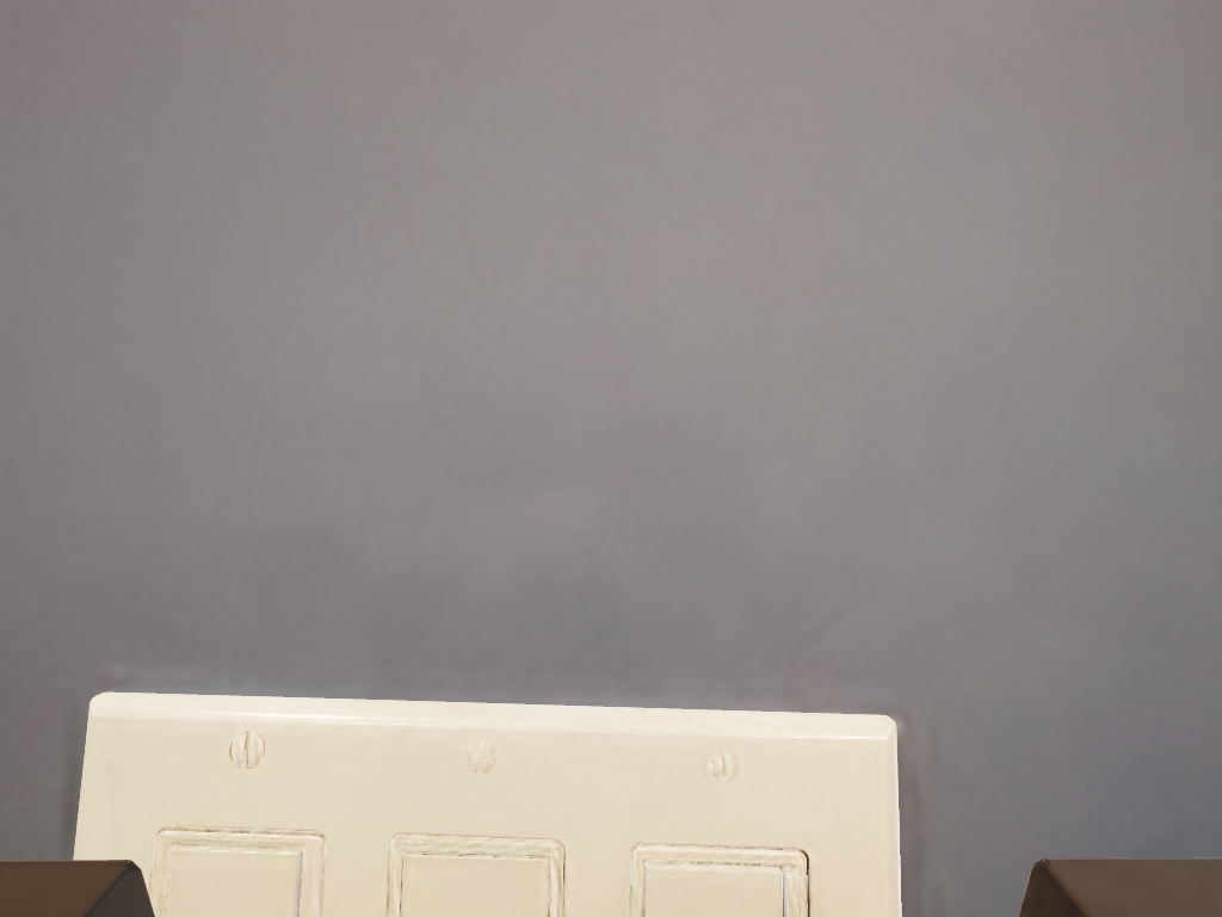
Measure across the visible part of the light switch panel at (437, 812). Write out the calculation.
True size ≈ 15.8 cm
Endpoints: (78, 802), (899, 826)
Apparent size = √((899 - 78)² + (826 - 802)²) = 821 px
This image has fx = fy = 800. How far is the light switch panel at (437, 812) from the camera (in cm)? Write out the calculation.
Depth = focal length × true size / apparent size = 800 × 15.8 / 821 = 15.4 cm
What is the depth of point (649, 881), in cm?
14.9
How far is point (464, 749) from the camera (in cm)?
15.5
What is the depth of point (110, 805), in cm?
15.6
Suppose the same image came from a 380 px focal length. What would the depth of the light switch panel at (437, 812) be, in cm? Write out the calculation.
Depth = focal length × true size / apparent size = 380 × 15.8 / 821 = 7.3 cm
